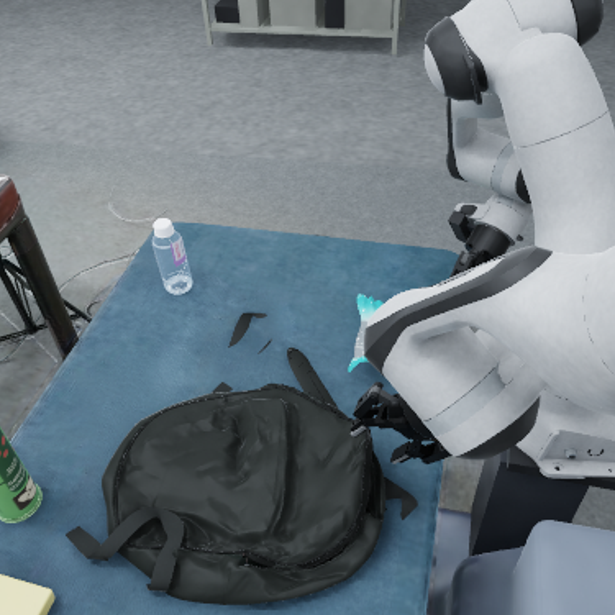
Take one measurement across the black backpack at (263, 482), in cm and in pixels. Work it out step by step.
Actual size ≈ 38.3 cm
Endpoints: (146, 584), (343, 413)
Apparent size = √((343 - 146)² + (584 - 413)²) = 261 px
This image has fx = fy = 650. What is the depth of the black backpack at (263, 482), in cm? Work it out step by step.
Depth = focal length × actual size / apparent size = 650 × 38.3 / 261 = 95.4 cm
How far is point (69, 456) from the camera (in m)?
1.07
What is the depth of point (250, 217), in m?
2.85
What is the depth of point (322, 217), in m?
2.83
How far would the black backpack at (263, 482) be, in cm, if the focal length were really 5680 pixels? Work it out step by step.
Depth = focal length × actual size / apparent size = 5680 × 38.3 / 261 = 833.5 cm
